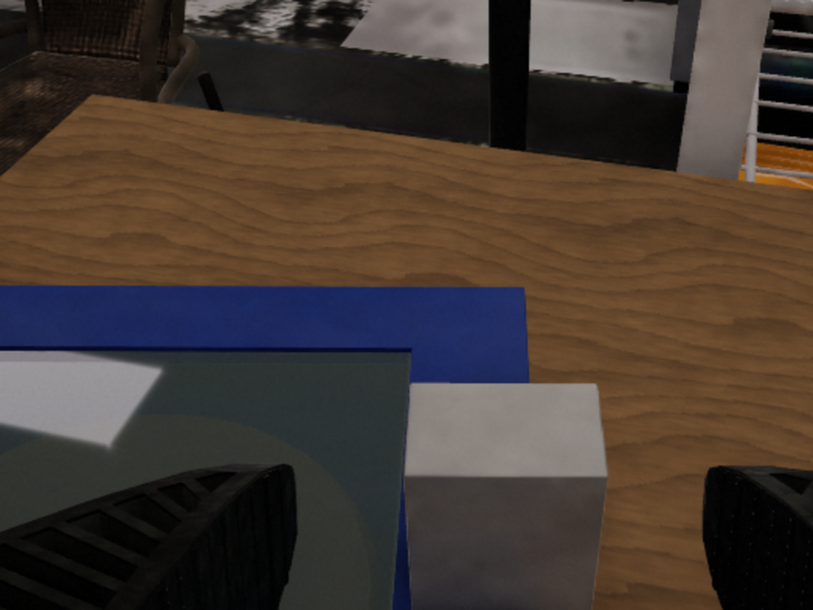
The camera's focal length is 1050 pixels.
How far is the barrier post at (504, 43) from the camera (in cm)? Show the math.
Physical size ≈ 5.8 cm
Endpoints: (489, 43), (529, 43)
Size in the image = 529 − 489 = 40 px
Distance from the camera = focal length × physical size / size in the image = 1050 × 5.8 / 40 = 152.2 cm
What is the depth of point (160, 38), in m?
1.582
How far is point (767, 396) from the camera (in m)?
0.182
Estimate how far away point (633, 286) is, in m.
0.206
